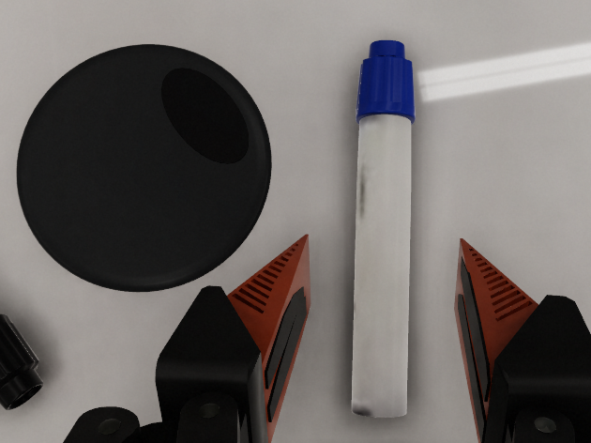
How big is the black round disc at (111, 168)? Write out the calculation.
Real span: about 9.0 cm
Edges: (16, 168), (271, 168)
Span in the image = 271 - 16 = 255 px
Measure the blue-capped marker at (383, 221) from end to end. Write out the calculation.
Real span: about 12.4 cm
Edges: (381, 417), (386, 40)
Span in the image = sqrt((386 - 381)^2 + (417 - 40)^2) = 377 px
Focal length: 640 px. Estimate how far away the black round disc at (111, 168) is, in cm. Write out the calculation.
Depth = focal length * real span / span in the image = 640 * 9.0 / 255 = 22.6 cm
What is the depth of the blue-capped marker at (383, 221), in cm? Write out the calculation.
Depth = focal length * real span / span in the image = 640 * 12.4 / 377 = 21.1 cm
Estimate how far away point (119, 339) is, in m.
0.223
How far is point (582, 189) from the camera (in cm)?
23.2
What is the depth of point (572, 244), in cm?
22.9
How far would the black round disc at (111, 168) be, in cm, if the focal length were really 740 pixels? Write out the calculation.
Depth = focal length * real span / span in the image = 740 * 9.0 / 255 = 26.1 cm
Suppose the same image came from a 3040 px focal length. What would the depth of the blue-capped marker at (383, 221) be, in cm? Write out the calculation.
Depth = focal length * real span / span in the image = 3040 * 12.4 / 377 = 100.0 cm
